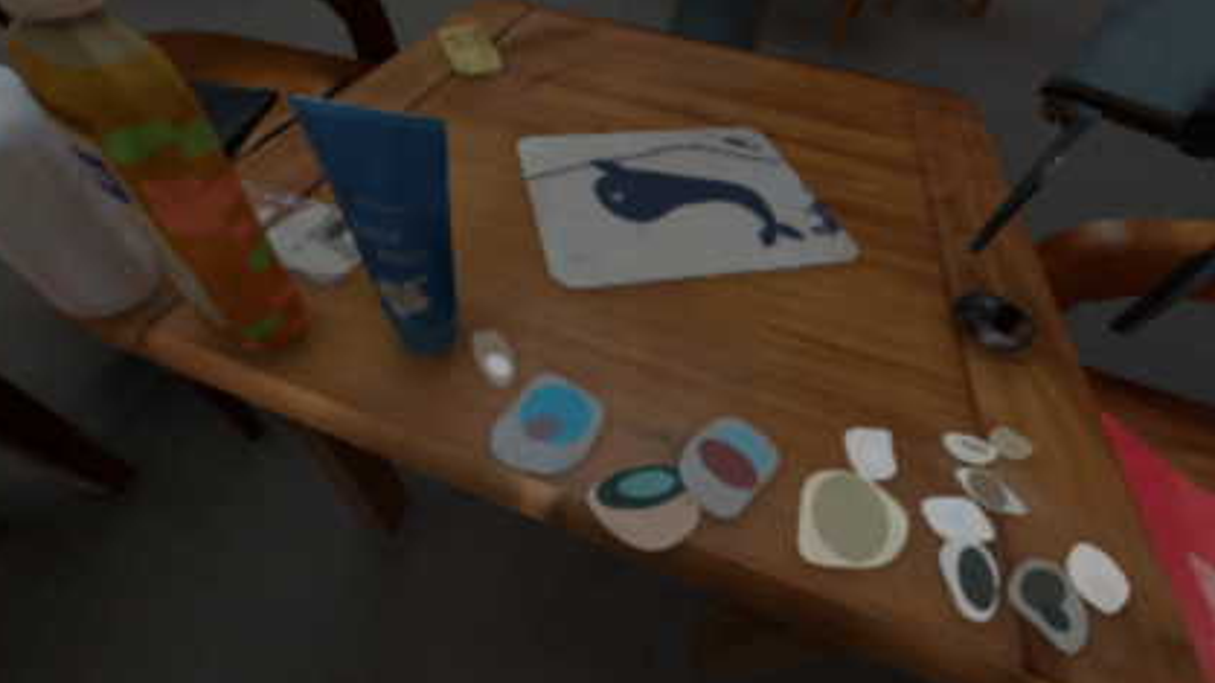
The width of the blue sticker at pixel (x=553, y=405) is 5 centimetres.
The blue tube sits 25 centimetres from the camera.
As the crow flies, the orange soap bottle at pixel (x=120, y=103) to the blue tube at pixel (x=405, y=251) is 12 centimetres.
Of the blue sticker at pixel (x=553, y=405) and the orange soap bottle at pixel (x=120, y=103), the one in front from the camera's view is the orange soap bottle.
